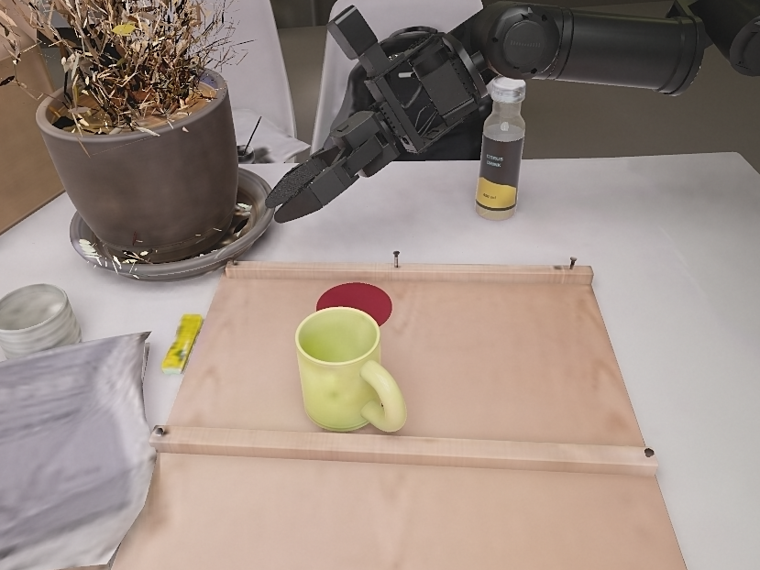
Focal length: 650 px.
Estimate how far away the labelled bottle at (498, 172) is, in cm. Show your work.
Real size ≈ 16.5 cm
Endpoints: (494, 220), (506, 102)
Size in the image = sqrt((506 - 494)^2 + (220 - 102)^2) = 119 px
Distance from the camera = focal length * real size / size in the image = 650 * 16.5 / 119 = 90.1 cm
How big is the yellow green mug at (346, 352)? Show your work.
Real size ≈ 11.8 cm
Endpoints: (340, 307), (358, 428)
Size in the image = sqrt((358 - 340)^2 + (428 - 307)^2) = 122 px
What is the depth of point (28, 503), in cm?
58.2
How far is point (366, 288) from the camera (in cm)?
80.0
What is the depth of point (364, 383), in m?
0.594
